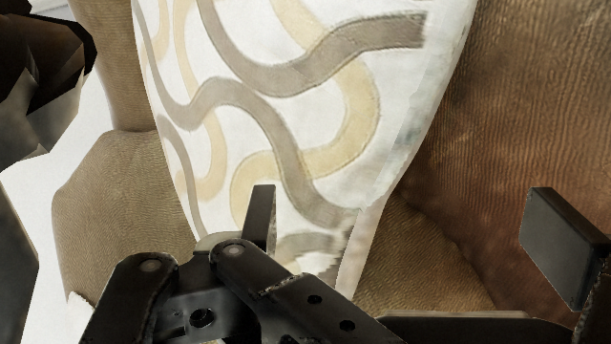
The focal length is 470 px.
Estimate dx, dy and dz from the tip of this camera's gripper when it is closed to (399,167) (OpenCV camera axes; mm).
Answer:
(32, -11, 150)

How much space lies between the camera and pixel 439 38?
25.9 centimetres

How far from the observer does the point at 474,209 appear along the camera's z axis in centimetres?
38.6

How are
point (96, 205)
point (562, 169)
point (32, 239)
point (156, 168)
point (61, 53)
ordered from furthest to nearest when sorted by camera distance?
1. point (32, 239)
2. point (96, 205)
3. point (156, 168)
4. point (562, 169)
5. point (61, 53)

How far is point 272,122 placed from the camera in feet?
1.023

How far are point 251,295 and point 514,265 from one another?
1.082 feet

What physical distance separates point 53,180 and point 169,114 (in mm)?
932

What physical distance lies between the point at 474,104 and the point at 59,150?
4.077ft

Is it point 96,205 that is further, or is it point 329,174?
point 96,205

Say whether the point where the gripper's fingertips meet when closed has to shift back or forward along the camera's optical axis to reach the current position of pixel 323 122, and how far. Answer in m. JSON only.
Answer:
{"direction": "forward", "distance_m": 0.126}

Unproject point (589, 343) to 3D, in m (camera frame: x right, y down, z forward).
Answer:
(0.048, 0.029, 0.079)

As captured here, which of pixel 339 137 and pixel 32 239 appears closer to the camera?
pixel 339 137

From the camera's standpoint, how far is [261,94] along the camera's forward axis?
30.9 centimetres

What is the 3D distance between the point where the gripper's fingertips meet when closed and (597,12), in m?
0.141

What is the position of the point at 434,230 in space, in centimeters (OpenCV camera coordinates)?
(12.2, 5.5, 44.3)

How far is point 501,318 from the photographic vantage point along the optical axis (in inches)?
3.72

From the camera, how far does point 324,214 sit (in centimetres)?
32.6

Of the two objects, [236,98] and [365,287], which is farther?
[365,287]

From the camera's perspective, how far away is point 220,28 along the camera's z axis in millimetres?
310

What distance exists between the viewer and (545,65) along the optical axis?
0.255 meters

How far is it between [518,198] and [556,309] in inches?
3.67

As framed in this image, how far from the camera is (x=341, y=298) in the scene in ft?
0.295

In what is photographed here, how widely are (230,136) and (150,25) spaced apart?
13.8 centimetres

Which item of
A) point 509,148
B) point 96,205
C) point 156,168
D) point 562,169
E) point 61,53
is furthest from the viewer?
point 96,205

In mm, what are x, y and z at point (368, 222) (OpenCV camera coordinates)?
(46, 37, 344)

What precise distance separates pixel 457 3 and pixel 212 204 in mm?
231

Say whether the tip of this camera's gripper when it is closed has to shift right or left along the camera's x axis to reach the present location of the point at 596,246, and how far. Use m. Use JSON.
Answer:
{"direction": "right", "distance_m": 0.043}
